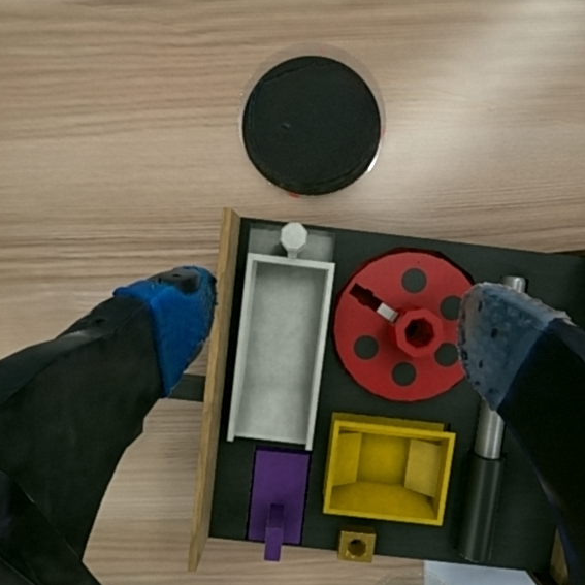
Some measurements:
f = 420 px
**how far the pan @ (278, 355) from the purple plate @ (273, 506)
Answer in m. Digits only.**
0.080

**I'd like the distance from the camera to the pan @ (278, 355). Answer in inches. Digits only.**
8.6

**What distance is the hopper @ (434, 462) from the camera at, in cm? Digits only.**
21.1

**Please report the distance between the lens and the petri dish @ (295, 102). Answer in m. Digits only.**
0.258

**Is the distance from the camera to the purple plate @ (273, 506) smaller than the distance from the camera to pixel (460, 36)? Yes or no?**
yes

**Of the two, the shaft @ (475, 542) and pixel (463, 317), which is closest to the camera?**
pixel (463, 317)

